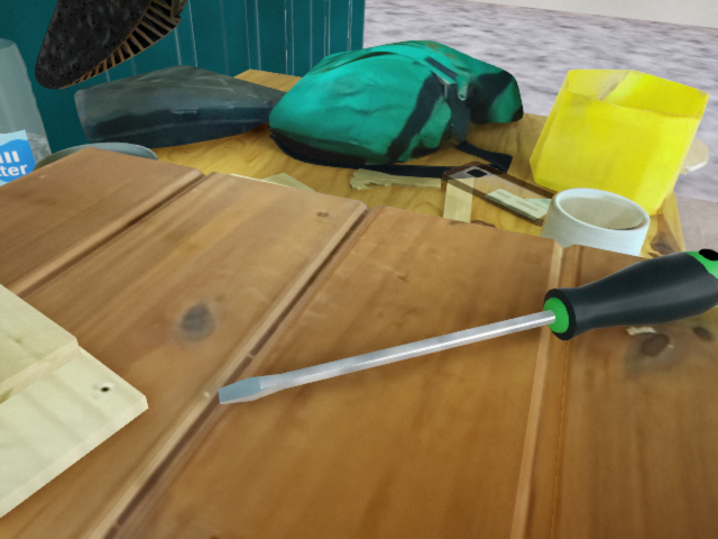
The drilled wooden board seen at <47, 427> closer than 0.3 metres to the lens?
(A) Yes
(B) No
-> A
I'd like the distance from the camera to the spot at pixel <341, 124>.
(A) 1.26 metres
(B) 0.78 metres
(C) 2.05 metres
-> B
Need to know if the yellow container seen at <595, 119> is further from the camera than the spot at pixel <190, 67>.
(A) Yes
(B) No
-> B
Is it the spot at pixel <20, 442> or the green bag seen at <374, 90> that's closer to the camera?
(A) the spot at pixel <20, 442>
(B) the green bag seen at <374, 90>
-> A
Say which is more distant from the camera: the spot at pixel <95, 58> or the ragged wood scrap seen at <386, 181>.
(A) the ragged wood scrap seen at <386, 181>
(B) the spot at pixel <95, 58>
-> A
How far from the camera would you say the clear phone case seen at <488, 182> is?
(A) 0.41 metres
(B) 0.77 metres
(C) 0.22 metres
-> B
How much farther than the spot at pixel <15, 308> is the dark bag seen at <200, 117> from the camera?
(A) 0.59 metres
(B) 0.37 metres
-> A
